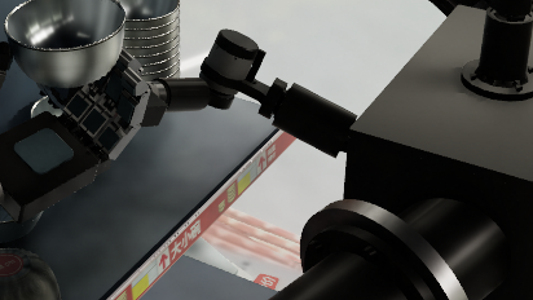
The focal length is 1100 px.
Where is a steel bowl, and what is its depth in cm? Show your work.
Location: (80, 40)
Edge pixels: (8, 39), (122, 39)
Apparent span = 122 - 8 = 114 px
Real span ≈ 13.0 cm
Depth = focal length * real span / apparent span = 1100 * 13.0 / 114 = 125.4 cm
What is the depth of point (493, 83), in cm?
95.4
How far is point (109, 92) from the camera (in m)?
1.350
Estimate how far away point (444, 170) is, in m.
0.871
